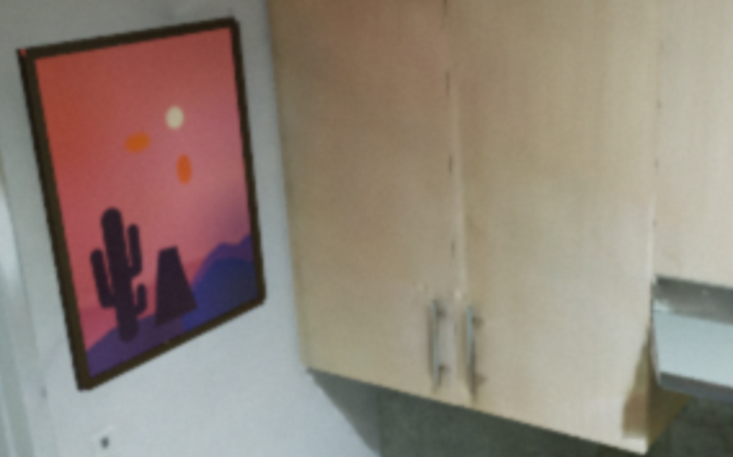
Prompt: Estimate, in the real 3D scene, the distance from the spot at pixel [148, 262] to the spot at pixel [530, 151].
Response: Estimated: 0.77 meters.

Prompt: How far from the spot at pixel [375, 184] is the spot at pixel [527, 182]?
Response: They're about 0.37 meters apart.

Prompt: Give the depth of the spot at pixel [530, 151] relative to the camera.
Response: 1.91 meters from the camera.

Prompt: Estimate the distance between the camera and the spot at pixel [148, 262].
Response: Looks like 2.01 meters.

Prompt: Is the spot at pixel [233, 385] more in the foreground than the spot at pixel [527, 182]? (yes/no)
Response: no

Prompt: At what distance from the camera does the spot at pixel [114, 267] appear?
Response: That's 1.95 meters.

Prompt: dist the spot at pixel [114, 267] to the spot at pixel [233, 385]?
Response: approx 0.46 meters

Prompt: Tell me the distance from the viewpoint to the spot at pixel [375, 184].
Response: 2.16 meters from the camera.

